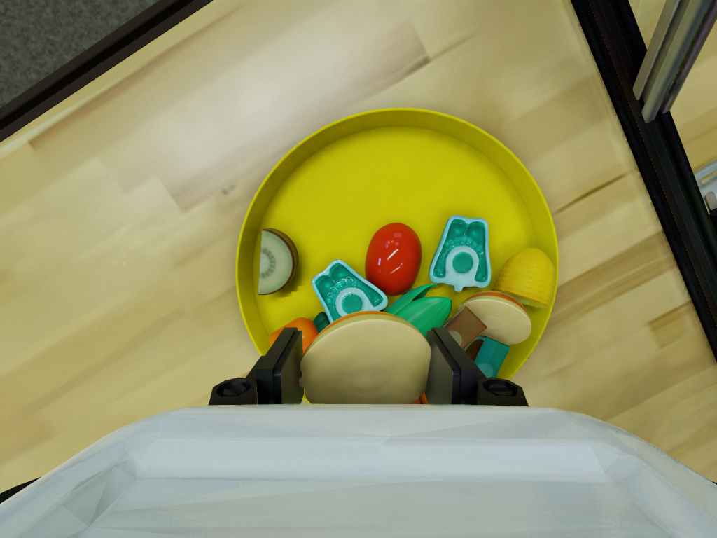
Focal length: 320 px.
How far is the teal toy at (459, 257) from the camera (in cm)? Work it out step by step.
True size: about 5.8 cm
Endpoints: (459, 215), (459, 292)
Size in the image = 292 - 215 = 77 px
Depth = focal length * true size / size in the image = 320 * 5.8 / 77 = 24.1 cm
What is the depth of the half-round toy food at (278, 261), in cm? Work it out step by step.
True size: about 4.7 cm
Endpoints: (277, 291), (281, 231)
Size in the image = sqrt((281 - 277)^2 + (291 - 231)^2) = 60 px
Depth = focal length * true size / size in the image = 320 * 4.7 / 60 = 25.1 cm
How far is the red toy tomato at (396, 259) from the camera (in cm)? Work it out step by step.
True size: about 4.4 cm
Endpoints: (366, 254), (420, 264)
Size in the image = sqrt((420 - 366)^2 + (264 - 254)^2) = 55 px
Depth = focal length * true size / size in the image = 320 * 4.4 / 55 = 25.6 cm
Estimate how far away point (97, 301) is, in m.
0.26
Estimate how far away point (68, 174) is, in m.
0.25
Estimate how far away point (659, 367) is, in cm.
28.5
